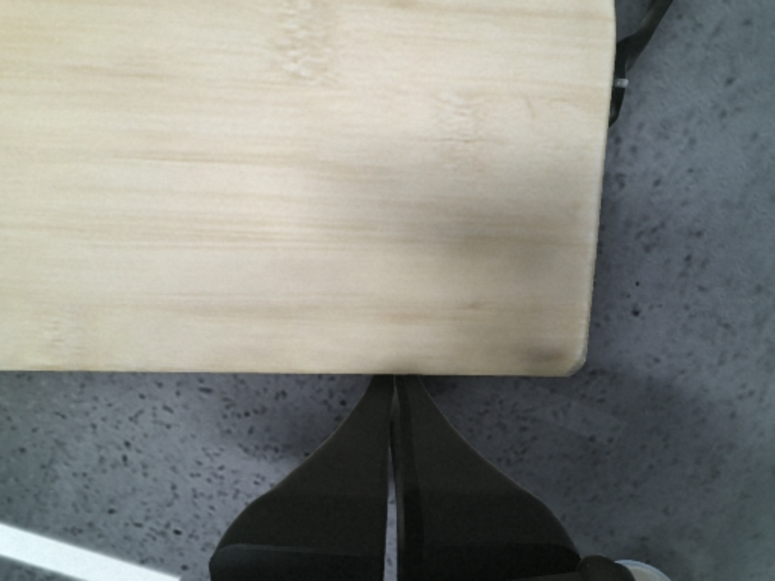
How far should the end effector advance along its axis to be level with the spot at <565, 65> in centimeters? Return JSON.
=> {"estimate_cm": 0.8}
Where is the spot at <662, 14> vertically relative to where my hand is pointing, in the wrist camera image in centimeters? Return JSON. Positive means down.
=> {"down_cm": -11.1}
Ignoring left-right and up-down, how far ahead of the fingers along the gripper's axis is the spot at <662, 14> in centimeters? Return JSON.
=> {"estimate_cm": 1.9}
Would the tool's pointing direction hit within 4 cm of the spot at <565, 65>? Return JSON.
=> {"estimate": false}
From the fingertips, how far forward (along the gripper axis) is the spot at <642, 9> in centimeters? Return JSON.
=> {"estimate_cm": 3.7}
